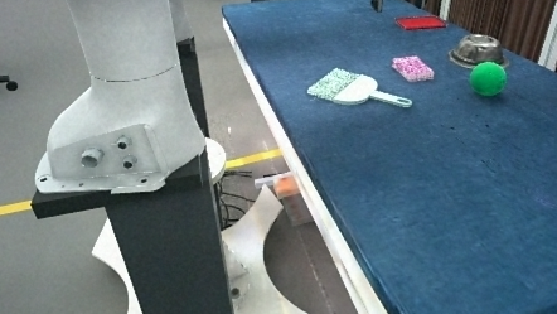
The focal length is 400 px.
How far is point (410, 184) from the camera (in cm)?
55.5
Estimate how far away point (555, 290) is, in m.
0.41
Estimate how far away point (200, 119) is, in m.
1.08
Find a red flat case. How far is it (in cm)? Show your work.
Pixel: (435, 22)
Edges: (395, 23), (445, 23)
Size in the image = 445 - 395 = 50 px
Actual size: about 13.9 cm
Distance = focal length * actual size / size in the image = 400 * 13.9 / 50 = 111.2 cm
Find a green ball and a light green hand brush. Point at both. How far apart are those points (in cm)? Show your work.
Green ball: pixel (492, 75), depth: about 73.7 cm
Light green hand brush: pixel (337, 77), depth: about 83.0 cm
Offset in the image plane: about 28.0 cm
Depth offset = 83.0 - 73.7 = 9.3 cm
Straight-line distance = sqrt(offset in the image plane^2 + depth offset^2) = sqrt(28.0^2 + 9.3^2) = 29.5 cm
